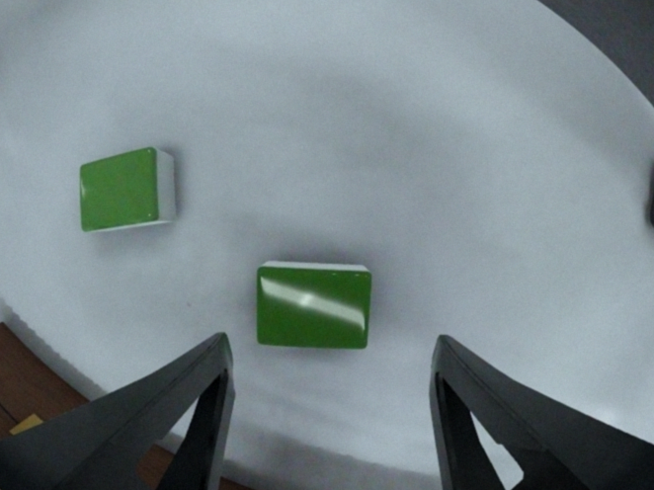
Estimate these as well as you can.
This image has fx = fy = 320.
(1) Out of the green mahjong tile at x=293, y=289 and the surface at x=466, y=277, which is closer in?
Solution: the green mahjong tile at x=293, y=289
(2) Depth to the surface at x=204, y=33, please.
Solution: 15.5 cm
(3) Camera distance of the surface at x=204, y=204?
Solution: 16.2 cm
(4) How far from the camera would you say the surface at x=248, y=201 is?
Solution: 16.2 cm
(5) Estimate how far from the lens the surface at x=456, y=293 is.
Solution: 16.6 cm
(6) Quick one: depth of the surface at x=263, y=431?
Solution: 17.1 cm
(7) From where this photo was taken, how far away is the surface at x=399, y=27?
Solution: 15.6 cm
